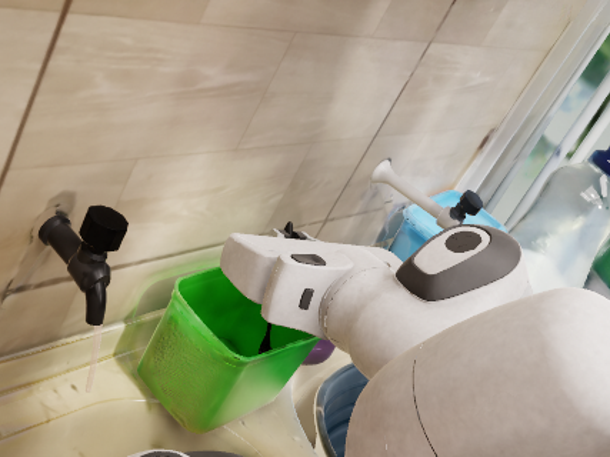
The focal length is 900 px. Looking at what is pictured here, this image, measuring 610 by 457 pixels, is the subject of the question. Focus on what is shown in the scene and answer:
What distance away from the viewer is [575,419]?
46.0cm

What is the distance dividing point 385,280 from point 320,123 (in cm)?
23.9

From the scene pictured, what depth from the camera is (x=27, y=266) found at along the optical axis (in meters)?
0.75

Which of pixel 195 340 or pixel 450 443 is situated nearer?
pixel 450 443

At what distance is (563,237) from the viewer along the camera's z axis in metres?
1.31

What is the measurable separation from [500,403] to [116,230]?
34.5cm

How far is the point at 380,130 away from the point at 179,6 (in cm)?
45.7

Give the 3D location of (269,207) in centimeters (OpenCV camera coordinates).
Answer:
(-4.0, -2.3, 100.7)

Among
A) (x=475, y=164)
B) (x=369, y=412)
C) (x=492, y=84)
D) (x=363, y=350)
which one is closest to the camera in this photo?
(x=369, y=412)

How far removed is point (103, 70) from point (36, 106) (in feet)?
0.19

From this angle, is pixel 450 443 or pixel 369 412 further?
pixel 369 412

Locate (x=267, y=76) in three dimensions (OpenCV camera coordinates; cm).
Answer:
(-3.4, -14.1, 82.9)

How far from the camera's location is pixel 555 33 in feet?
4.32

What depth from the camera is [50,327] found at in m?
0.84

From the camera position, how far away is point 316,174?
1.04m

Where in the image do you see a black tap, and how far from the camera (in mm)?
(90, 260), 707 mm

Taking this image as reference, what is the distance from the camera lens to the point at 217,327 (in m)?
1.03

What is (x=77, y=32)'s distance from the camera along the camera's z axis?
0.62m
